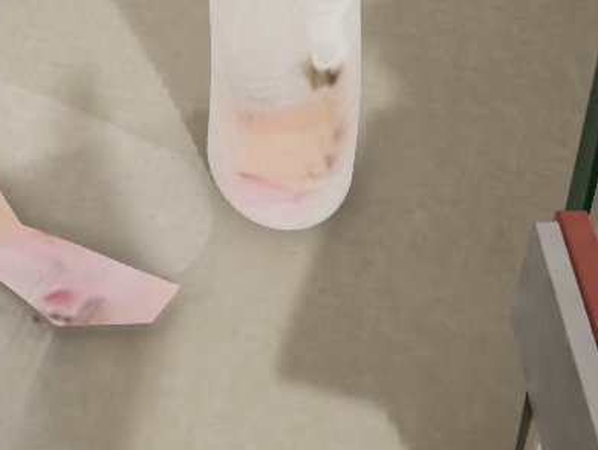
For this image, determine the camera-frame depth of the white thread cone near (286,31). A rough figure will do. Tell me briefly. I'd estimate 31cm.
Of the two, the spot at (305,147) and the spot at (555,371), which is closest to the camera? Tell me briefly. The spot at (555,371) is the nearer one.
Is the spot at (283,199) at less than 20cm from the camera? No.
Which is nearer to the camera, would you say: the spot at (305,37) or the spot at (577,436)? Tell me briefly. The spot at (577,436), I think.
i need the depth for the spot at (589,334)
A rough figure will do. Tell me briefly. The spot at (589,334) sits about 13cm away.
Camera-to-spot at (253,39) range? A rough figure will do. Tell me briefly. Approximately 31cm.
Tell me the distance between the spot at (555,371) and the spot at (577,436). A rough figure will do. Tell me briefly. Straight line: 1cm.
